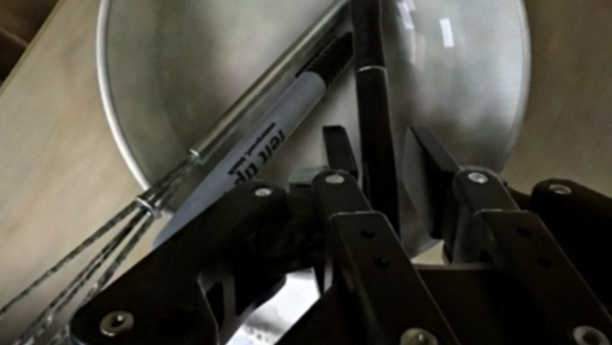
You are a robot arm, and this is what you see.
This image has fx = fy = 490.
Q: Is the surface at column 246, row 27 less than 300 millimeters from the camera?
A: Yes
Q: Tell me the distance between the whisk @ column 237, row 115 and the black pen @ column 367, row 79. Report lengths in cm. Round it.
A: Roughly 5 centimeters in a straight line.
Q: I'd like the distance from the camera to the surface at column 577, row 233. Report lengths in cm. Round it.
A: Roughly 13 centimeters from the viewpoint.
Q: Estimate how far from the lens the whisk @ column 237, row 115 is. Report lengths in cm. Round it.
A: That's 15 centimeters.
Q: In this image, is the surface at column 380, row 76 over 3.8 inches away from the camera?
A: Yes
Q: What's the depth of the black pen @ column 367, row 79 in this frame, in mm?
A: Somewhere near 168 millimeters.
